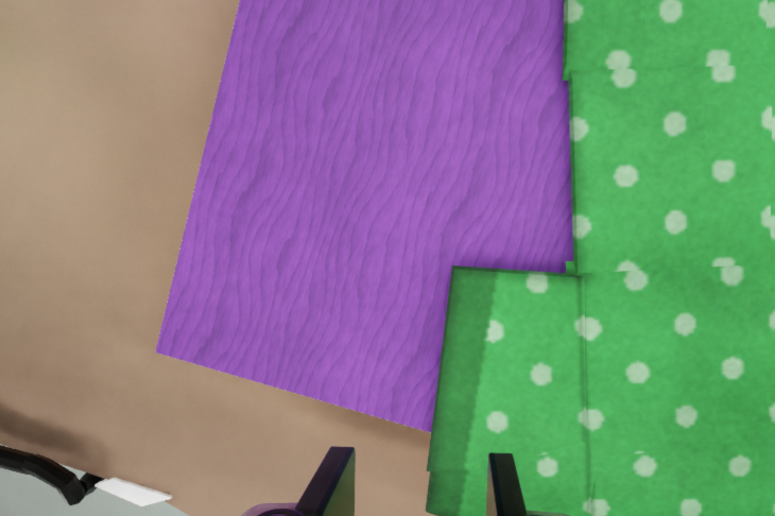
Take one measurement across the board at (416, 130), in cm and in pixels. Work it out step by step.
Real span ≈ 13.7 cm
Edges: (219, 83), (571, 168)
Apparent span = √((571 - 219)² + (168 - 83)²) = 362 px
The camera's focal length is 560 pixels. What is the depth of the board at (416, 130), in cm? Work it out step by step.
Distance from the camera = focal length · real span / apparent span = 560 · 13.7 / 362 = 21.2 cm
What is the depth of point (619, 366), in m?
0.214
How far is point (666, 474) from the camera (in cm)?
21.7
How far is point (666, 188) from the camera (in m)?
0.207
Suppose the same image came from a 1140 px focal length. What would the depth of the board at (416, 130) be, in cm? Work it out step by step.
Distance from the camera = focal length · real span / apparent span = 1140 · 13.7 / 362 = 43.1 cm
